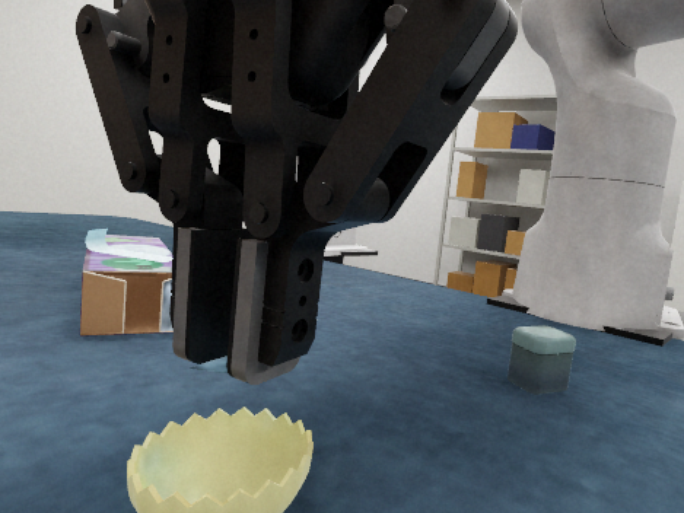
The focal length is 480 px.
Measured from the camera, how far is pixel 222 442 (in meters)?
0.16

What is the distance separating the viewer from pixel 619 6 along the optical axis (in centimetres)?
42.3

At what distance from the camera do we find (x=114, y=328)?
0.958ft

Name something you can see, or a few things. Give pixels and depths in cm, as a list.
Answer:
- small rounded box [546,367]: 25.6 cm
- yellow jagged-rim small cup [255,483]: 15.3 cm

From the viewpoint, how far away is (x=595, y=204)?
0.43 metres

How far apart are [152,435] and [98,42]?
113 millimetres

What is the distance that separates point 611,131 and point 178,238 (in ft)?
1.39

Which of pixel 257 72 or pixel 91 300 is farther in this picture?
pixel 91 300

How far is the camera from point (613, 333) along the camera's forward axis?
1.373 feet

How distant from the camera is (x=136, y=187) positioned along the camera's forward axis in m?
0.14

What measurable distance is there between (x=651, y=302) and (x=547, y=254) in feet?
0.34

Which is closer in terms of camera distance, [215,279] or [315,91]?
[315,91]

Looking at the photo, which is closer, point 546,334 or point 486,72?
point 486,72

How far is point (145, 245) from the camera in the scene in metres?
0.42

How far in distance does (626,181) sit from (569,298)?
4.80 inches

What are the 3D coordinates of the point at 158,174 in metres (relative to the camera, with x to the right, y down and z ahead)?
(-0.051, -0.023, 0.143)

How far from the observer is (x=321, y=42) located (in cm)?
10.9

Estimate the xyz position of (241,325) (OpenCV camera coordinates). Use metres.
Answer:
(-0.025, 0.017, 0.124)
